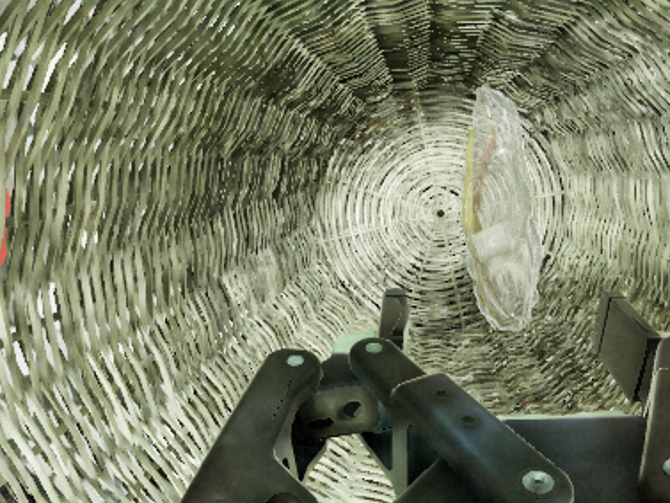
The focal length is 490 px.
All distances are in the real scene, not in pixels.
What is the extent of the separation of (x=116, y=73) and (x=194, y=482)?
0.353 ft

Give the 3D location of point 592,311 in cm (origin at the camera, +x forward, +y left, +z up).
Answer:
(26.0, -15.3, -3.5)

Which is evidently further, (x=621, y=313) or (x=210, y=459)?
(x=621, y=313)

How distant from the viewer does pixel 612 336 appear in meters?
0.135

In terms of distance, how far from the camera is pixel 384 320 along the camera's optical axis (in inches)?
5.23

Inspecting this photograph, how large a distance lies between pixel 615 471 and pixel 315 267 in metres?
0.275

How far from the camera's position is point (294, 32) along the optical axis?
177 millimetres

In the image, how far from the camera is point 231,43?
152 millimetres

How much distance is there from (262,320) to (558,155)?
217 mm

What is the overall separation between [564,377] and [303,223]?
0.624 ft

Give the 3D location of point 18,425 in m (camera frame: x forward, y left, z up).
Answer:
(0.117, 0.095, -0.047)

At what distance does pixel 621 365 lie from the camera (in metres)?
0.127

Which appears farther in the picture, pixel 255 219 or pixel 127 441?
pixel 255 219

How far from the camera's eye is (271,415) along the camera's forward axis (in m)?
0.092

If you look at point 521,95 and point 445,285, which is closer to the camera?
point 521,95

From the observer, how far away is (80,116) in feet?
0.381

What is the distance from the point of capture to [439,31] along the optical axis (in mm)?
213

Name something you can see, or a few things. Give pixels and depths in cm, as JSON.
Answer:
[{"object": "clear plastic packet", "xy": [491, 247], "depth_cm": 28.9}, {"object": "woven wicker basket", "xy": [455, 7], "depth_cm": 18.4}]
